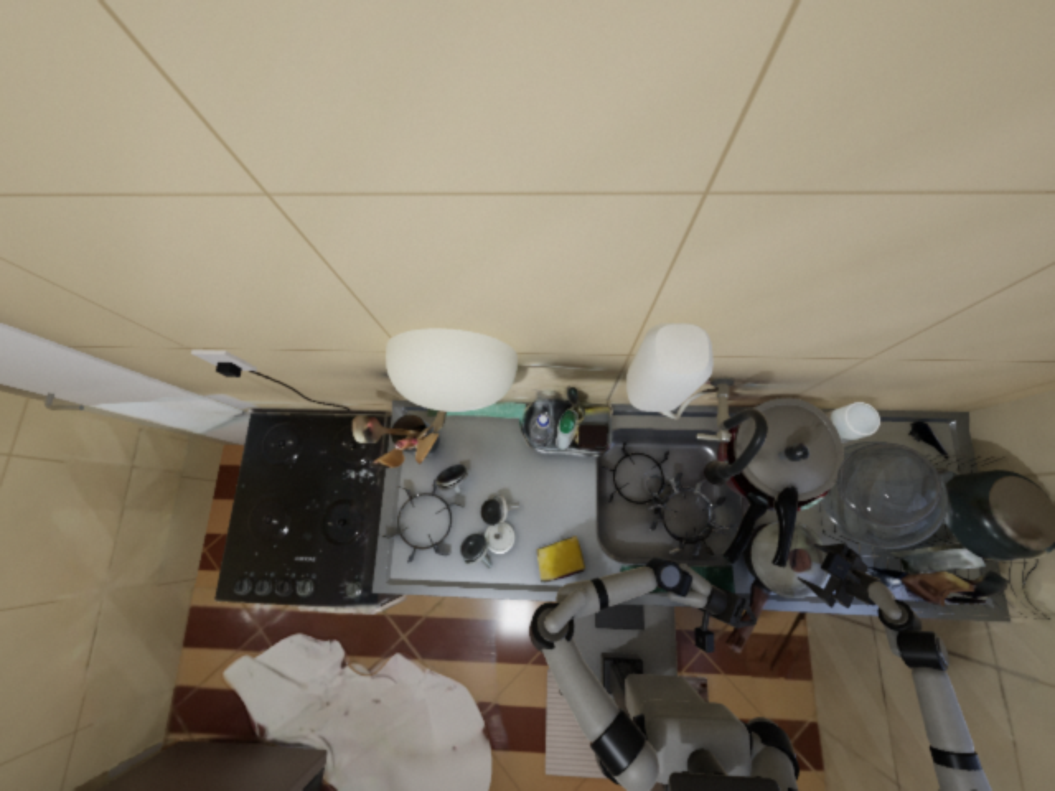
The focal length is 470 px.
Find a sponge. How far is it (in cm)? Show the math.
Pixel: (569, 549)
Edge pixels: (539, 567), (581, 552)
Apparent size = √((581 − 539)² + (567 − 552)²) = 45 px
True size ≈ 11.8 cm
Distance = focal length × true size / apparent size = 470 × 11.8 / 45 = 123.2 cm
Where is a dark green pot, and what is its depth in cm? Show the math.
Pixel: (1008, 519)
Edge pixels: (999, 470), (999, 559)
Apparent size = 559 − 470 = 89 px
True size ≈ 20.2 cm
Distance = focal length × true size / apparent size = 470 × 20.2 / 89 = 106.7 cm
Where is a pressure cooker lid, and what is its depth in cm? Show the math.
Pixel: (778, 467)
Edge pixels: (775, 564), (804, 400)
Apparent size = √((804 − 775)² + (564 − 400)²) = 167 px
True size ≈ 40.5 cm
Distance = focal length × true size / apparent size = 470 × 40.5 / 167 = 114.0 cm
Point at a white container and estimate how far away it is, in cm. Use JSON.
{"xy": [843, 419], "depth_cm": 113.5}
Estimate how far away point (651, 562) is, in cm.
106.5
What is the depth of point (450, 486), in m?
1.252
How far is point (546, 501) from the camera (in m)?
1.305
